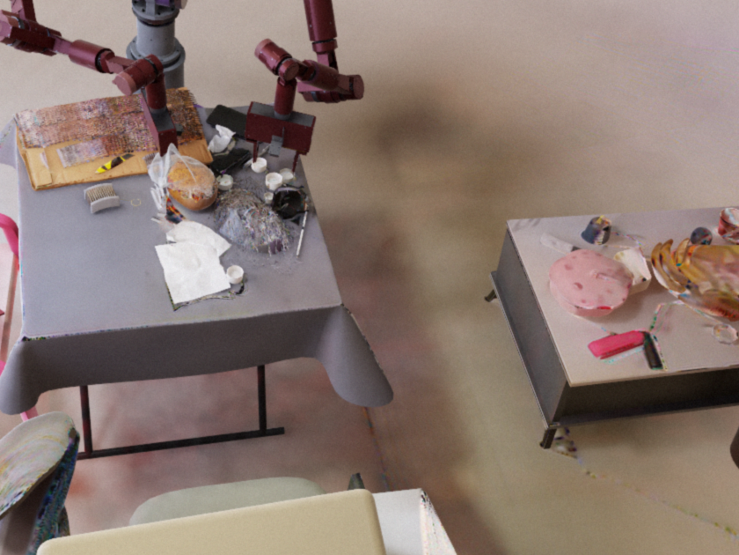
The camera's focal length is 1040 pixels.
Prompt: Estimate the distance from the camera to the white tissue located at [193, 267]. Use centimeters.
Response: Around 245 cm

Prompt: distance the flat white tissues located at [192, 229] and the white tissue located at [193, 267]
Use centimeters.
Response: Around 12 cm

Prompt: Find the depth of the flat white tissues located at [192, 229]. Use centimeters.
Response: Around 252 cm

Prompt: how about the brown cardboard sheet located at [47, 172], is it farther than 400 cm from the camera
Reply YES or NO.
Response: NO

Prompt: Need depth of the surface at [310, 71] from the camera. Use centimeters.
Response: Around 250 cm

